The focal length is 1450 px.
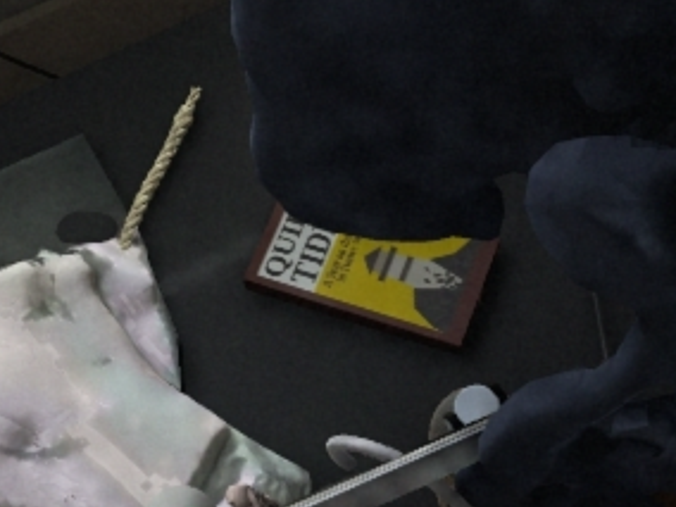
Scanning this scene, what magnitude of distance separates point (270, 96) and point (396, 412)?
0.490 m

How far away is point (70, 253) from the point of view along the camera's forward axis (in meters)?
1.152

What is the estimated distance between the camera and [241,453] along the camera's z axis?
41.39 inches

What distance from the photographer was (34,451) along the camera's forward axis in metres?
1.051

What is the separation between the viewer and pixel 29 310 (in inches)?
42.83

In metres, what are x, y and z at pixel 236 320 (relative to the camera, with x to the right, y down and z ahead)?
(-0.079, 0.053, 1.152)

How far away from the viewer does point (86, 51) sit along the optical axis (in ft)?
5.768

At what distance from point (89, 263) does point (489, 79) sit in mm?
603

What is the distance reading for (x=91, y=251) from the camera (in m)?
1.156

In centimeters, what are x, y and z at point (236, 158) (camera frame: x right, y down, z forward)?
(-8.3, -7.9, 121.6)

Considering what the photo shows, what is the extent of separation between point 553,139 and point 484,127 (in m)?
0.045

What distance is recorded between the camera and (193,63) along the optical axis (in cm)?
126.1

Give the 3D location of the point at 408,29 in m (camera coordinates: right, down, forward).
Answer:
(0.027, -0.086, 0.560)

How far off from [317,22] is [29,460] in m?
0.582

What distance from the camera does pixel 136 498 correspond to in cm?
103.0

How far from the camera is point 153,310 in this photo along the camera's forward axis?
115.4cm
